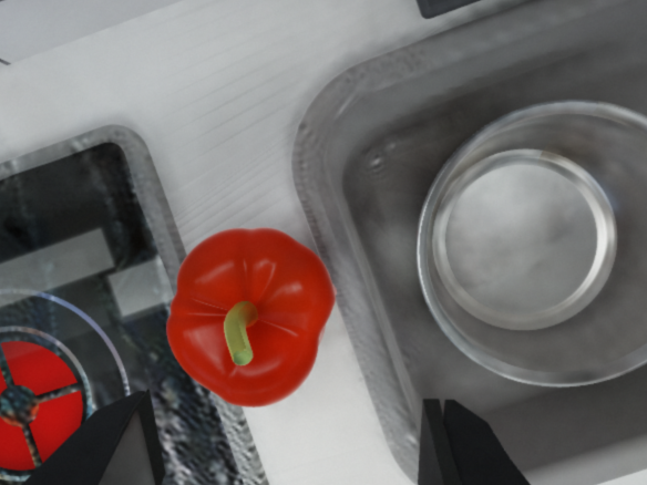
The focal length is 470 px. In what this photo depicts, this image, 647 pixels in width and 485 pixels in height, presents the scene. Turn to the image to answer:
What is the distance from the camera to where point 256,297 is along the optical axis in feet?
0.43

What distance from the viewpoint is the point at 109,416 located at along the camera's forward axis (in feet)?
0.28

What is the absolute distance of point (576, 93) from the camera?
9.09 inches

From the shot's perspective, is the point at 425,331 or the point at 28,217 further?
the point at 425,331

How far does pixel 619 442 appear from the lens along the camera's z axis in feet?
0.59

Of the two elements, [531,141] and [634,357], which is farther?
[531,141]

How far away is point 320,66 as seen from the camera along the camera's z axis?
0.594 feet

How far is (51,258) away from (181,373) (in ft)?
0.22

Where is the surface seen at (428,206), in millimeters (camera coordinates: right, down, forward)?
(41, -14, 186)

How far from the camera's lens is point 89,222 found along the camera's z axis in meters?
0.18

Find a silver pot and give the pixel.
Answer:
(557, 286)

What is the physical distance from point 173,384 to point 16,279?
2.89 inches

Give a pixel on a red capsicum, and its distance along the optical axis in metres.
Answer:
[238, 293], 0.132 metres

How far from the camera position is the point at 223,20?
18.1cm

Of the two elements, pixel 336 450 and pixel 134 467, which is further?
pixel 336 450

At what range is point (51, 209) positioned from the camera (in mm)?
183

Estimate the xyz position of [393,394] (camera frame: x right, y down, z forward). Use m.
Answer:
(0.027, 0.057, 0.179)

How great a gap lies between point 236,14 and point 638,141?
16.8 cm

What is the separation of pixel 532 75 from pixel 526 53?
3.5 cm
